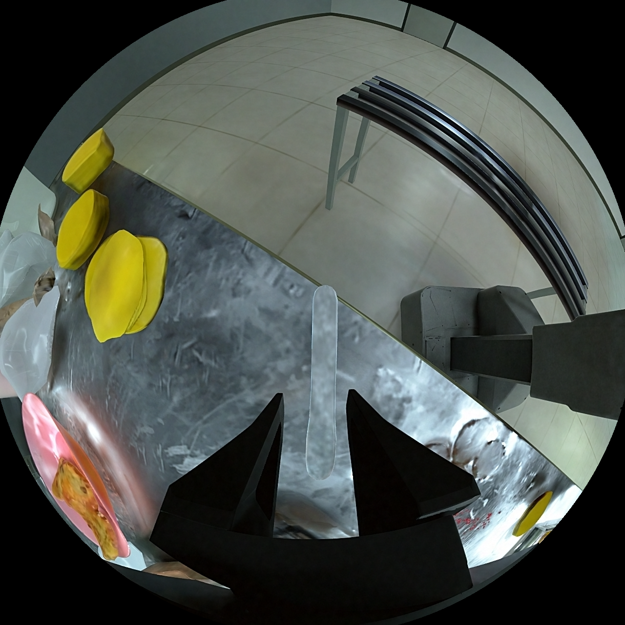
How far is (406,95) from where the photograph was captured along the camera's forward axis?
0.42 m

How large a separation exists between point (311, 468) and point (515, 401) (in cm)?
91.6

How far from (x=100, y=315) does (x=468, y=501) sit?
23.4 centimetres

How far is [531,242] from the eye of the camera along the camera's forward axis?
390 mm

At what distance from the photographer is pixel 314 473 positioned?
126 mm

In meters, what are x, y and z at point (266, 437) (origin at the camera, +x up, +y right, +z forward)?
(-0.042, -0.016, 0.066)

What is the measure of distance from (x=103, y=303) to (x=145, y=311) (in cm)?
4.9

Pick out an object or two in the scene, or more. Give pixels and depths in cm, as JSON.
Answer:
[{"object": "slatted bench", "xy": [483, 173], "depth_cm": 40.1}, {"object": "small spatula", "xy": [326, 456], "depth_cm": 12.8}]

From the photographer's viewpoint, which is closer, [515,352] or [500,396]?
[515,352]

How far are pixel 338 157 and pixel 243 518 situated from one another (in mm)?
873

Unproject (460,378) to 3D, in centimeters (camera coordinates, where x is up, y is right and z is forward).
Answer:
(-24.7, 55.5, 68.7)

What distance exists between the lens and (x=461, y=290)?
2.371ft

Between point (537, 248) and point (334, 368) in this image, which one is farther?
point (537, 248)

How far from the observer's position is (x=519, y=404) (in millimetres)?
568

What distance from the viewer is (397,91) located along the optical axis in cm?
42.1

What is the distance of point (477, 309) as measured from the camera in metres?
0.71

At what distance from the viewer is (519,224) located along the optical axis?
1.285 feet

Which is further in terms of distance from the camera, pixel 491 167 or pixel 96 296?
pixel 491 167
